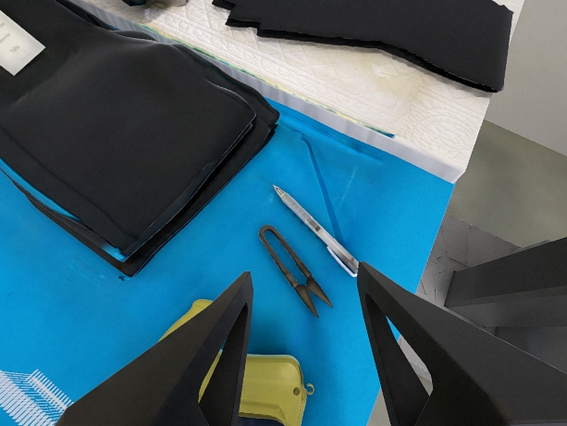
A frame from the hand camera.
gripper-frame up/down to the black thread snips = 87 mm down
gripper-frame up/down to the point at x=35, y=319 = 100 mm down
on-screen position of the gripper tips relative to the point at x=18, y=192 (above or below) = below
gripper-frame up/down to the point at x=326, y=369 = 129 mm down
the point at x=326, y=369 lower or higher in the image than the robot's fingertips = lower
